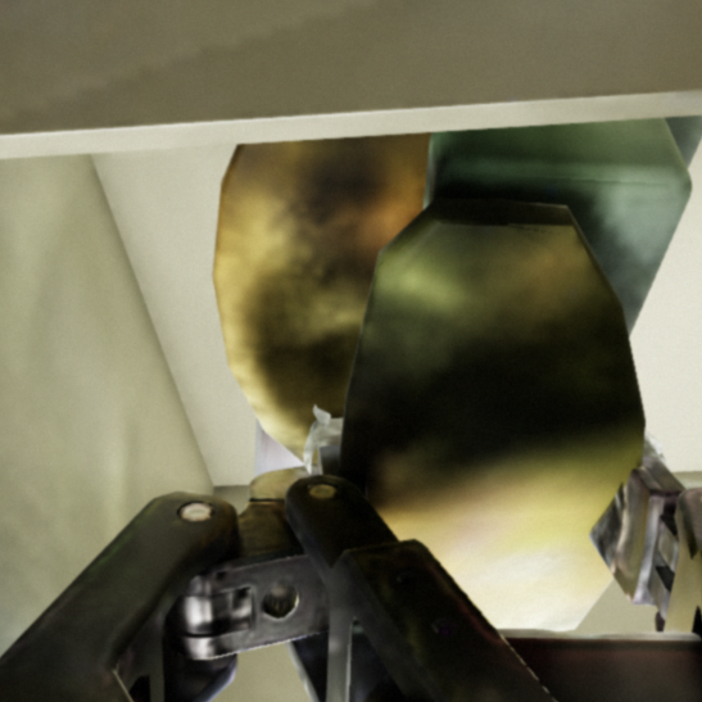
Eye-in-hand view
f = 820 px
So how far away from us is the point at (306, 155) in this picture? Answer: 11.7 centimeters
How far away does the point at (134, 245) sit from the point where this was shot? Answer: 28.8 centimeters
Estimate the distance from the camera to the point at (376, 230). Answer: 12.6 centimeters
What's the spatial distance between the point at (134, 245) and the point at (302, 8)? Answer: 23.8 centimeters
